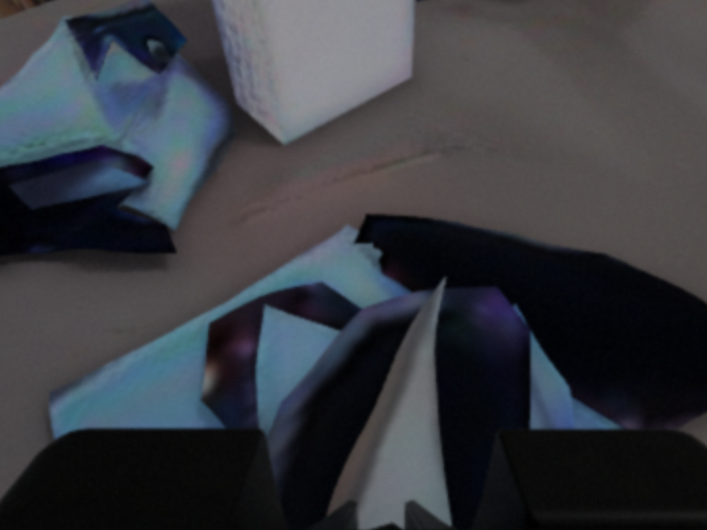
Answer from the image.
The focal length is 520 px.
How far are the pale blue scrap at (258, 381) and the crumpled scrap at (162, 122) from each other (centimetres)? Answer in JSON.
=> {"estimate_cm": 18.5}
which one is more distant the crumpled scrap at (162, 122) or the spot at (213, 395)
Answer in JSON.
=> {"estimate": "crumpled scrap at (162, 122)"}
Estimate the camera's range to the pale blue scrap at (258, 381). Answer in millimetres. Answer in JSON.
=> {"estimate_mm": 208}
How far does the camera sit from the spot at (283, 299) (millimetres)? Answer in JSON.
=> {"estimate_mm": 234}
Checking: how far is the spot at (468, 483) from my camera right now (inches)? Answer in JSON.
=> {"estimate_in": 7.0}
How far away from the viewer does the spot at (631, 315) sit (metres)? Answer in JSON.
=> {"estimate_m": 0.234}
